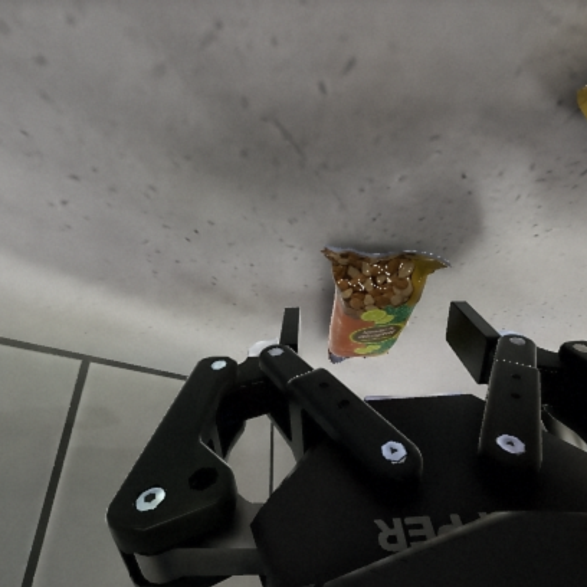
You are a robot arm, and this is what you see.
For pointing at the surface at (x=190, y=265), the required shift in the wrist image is up.
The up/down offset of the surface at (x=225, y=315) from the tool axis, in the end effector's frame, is 2 centimeters down.
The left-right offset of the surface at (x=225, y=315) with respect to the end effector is 8 centimeters to the left.
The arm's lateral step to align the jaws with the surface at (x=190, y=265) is 9 centimeters to the left.
